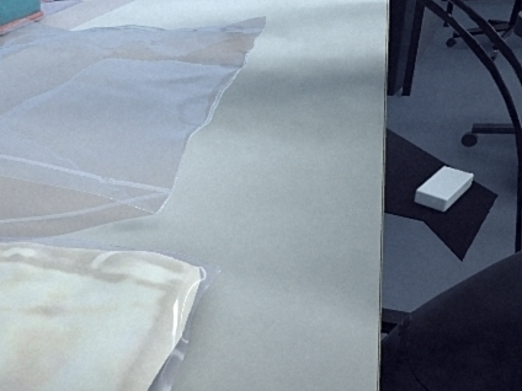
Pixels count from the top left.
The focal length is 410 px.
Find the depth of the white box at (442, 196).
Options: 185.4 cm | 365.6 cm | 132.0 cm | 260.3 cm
132.0 cm

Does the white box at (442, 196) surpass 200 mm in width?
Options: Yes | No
No

